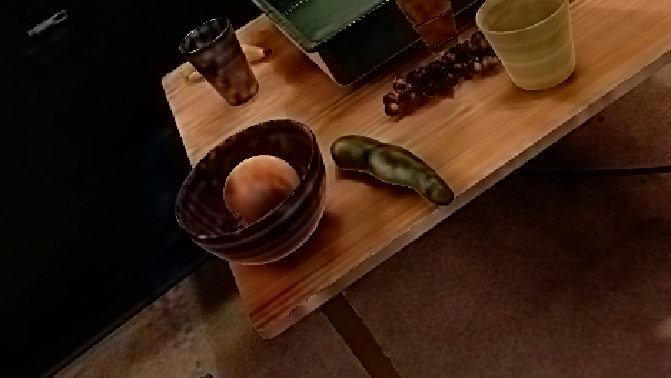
Guess the length of the dark grey cup seen at (223, 50).
(1) 7.7 inches
(2) 4.6 inches
(2)
how wide the dark grey cup seen at (223, 50) is?
(1) 8.2 inches
(2) 2.5 inches
(3) 4.5 inches
(4) 14.8 inches
(2)
Give the depth of the dark grey cup seen at (223, 50) relative to the camera.
(1) 16.4 inches
(2) 32.3 inches
(2)
How far apart are the green cup seen at (527, 46) and the dark grey cup seen at (223, 50) in real space, point to point?
(1) 10.4 inches
(2) 31.4 inches
(3) 15.0 inches
(4) 21.7 inches
(3)
what is distance of the dark round container seen at (211, 212) to the camera
(1) 39.9 inches
(2) 16.1 inches
(3) 25.3 inches
(4) 10.2 inches
(3)
